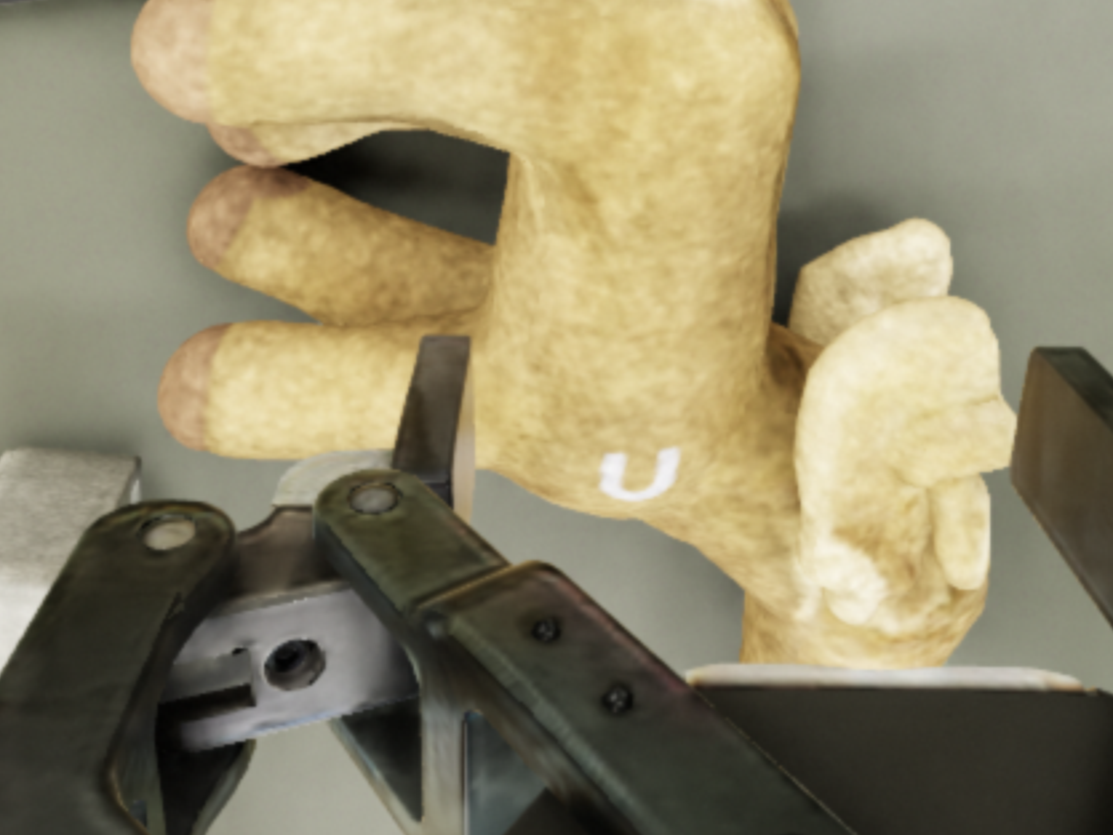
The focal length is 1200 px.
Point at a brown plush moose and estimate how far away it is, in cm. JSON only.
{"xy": [754, 417], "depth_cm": 22.2}
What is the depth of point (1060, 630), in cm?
29.7
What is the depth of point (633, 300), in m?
0.202
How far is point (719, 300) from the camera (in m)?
0.206
